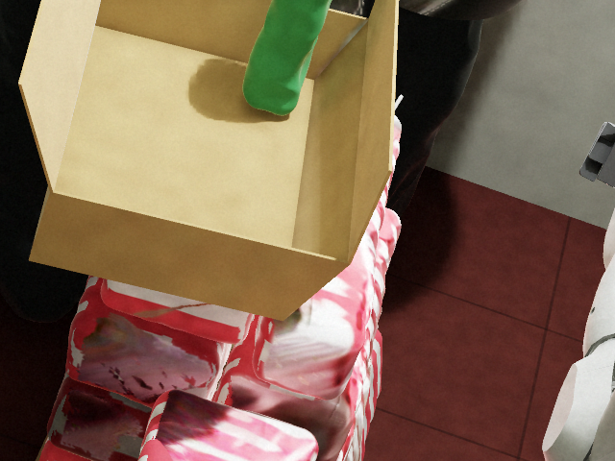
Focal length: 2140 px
Prompt: For my depth test, please say which of the spot at (x=250, y=207) and the spot at (x=418, y=444) is the farther object.
Response: The spot at (x=418, y=444).

Prompt: distance camera the spot at (x=168, y=369)
Response: 2.60 m.

Prompt: What is the true 3D distance from the spot at (x=277, y=152) to the spot at (x=250, y=207)?
Response: 0.12 m.

Prompt: What distance is the spot at (x=354, y=196) from the camera at?
Response: 2.51 m.

